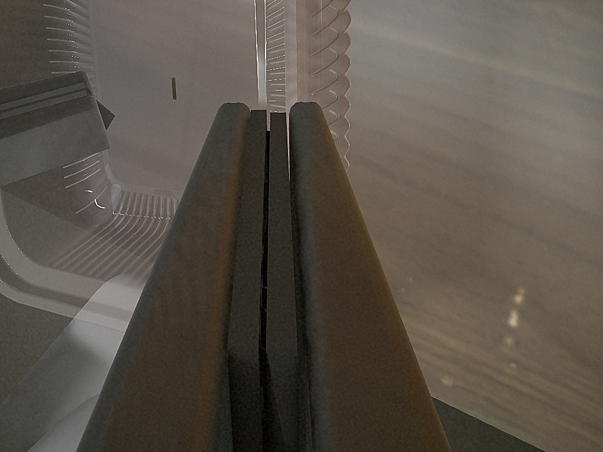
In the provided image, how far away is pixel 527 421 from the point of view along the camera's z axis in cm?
21.4

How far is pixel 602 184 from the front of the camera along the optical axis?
0.184 m

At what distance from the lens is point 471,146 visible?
0.650 ft

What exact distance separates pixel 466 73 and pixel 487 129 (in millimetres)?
17

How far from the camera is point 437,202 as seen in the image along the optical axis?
0.208 meters

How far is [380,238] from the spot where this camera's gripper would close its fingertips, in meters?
0.132

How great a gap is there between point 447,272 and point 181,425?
0.606 feet

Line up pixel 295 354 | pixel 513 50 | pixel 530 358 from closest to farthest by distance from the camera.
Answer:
1. pixel 295 354
2. pixel 513 50
3. pixel 530 358

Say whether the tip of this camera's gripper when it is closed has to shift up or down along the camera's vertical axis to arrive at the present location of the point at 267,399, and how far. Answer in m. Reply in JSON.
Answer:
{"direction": "down", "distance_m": 0.017}

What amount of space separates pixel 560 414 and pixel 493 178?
0.249ft

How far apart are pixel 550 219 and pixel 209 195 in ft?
0.504

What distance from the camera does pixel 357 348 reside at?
1.63 inches

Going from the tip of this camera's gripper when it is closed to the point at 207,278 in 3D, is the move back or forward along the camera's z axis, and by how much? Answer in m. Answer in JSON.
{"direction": "back", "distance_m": 0.044}

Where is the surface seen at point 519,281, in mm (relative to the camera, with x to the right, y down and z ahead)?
(65, 17, 203)

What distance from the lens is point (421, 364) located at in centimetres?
22.7

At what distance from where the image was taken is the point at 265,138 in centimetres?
7.7

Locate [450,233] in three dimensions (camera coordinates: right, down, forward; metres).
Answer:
(0.046, 0.002, 0.209)

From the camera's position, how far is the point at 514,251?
0.659 feet

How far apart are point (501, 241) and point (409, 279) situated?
0.108 ft

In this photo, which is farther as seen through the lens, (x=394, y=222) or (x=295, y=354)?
(x=394, y=222)

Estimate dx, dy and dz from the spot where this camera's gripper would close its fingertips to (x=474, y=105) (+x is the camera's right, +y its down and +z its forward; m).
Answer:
(0.053, -0.030, 0.102)

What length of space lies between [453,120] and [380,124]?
0.075 ft

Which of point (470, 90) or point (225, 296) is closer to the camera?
point (225, 296)

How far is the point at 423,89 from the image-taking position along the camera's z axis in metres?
0.200

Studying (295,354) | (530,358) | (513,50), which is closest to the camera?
(295,354)

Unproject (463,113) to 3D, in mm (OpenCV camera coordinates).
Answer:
(47, -32, 196)
